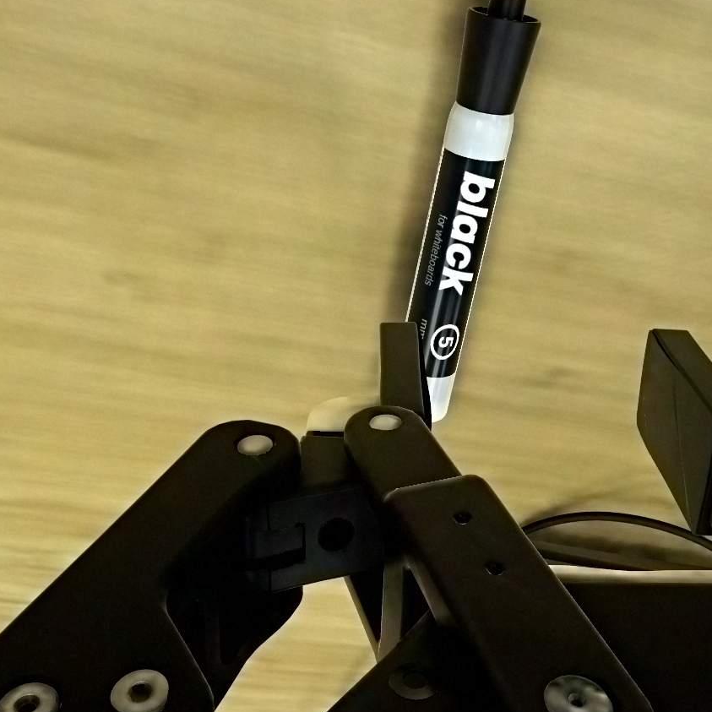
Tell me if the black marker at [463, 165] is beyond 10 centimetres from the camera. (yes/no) Yes.
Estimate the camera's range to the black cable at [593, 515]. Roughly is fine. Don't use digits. Thirty centimetres.
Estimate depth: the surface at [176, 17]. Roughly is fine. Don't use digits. Twenty-two centimetres.
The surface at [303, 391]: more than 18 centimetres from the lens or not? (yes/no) Yes.
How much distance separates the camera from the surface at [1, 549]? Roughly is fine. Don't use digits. Twenty-nine centimetres.
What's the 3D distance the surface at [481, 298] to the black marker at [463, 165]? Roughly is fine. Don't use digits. Five centimetres.
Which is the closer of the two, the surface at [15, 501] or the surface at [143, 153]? The surface at [143, 153].
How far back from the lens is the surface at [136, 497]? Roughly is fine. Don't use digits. Twenty-nine centimetres.
